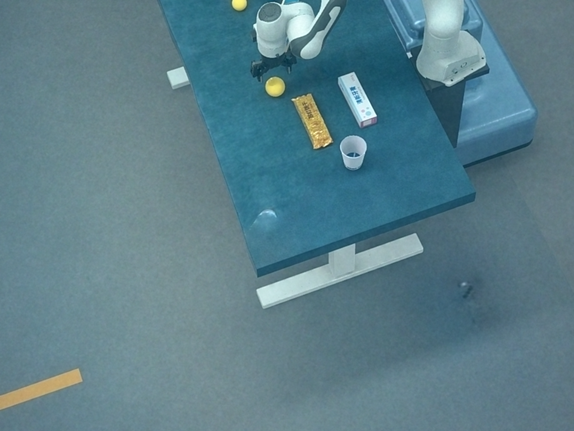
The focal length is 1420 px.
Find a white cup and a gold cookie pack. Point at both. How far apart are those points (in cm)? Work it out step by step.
White cup: pixel (353, 145), depth ≈ 442.8 cm
Gold cookie pack: pixel (306, 110), depth ≈ 450.7 cm
Difference in the image plane ≈ 18.5 cm
Depth difference = 450.7 − 442.8 = 7.9 cm
Straight-line distance = √(difference in the image plane² + depth difference²) = √(18.5² + 7.9²) = 20.1 cm
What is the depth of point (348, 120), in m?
4.527
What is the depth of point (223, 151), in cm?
448.5
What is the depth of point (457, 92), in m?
4.661
